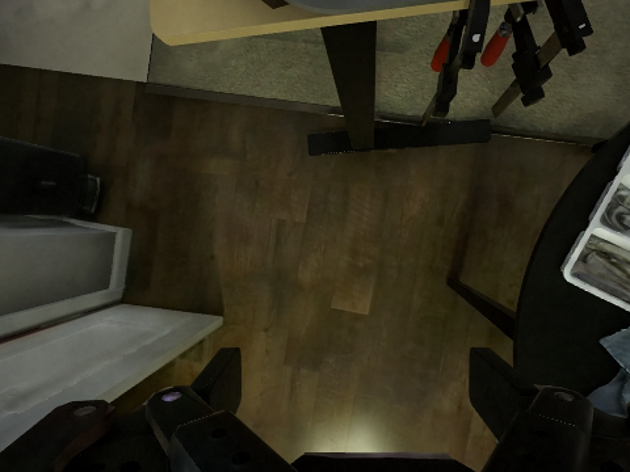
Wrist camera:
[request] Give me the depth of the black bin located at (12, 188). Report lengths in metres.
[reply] The z-distance from the camera to the black bin located at (12, 188) is 1.28 m.
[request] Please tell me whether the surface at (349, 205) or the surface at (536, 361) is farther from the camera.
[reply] Of the two, the surface at (349, 205) and the surface at (536, 361), the farther is the surface at (349, 205).
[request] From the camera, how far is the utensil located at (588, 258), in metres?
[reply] From the viewpoint of this photo, the utensil located at (588, 258) is 0.58 m away.
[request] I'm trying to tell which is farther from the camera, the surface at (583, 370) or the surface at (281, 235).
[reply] Of the surface at (583, 370) and the surface at (281, 235), the camera is farther from the surface at (281, 235).
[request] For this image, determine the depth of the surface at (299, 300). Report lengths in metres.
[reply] In this image, the depth of the surface at (299, 300) is roughly 1.43 m.
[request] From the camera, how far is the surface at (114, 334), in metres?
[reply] The surface at (114, 334) lies at roughly 1.18 m from the camera.
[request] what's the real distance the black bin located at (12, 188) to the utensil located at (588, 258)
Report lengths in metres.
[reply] The distance separating the black bin located at (12, 188) and the utensil located at (588, 258) is roughly 1.66 m.
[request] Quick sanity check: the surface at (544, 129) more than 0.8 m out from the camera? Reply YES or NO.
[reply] YES
